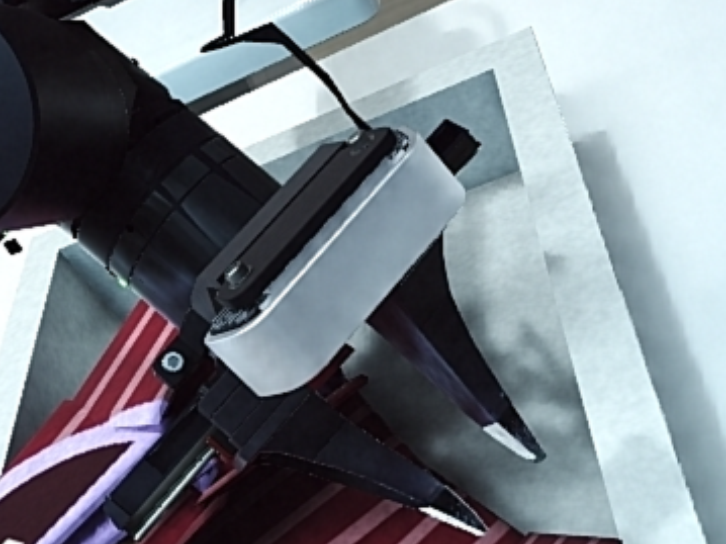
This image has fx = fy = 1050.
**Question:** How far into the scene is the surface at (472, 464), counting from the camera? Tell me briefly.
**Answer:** Estimated at 41.0 cm.

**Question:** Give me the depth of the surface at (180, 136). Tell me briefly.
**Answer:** Around 32.3 cm.

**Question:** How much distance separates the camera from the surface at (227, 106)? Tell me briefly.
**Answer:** Looks like 71.6 cm.

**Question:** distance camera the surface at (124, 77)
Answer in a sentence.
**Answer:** I'd estimate 32.1 cm.

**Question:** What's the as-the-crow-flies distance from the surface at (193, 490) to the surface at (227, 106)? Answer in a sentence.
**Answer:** They're about 38.4 cm apart.

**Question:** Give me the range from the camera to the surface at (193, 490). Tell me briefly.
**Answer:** Looks like 38.5 cm.

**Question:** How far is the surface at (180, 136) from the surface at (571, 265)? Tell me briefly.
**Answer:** Roughly 14.6 cm.

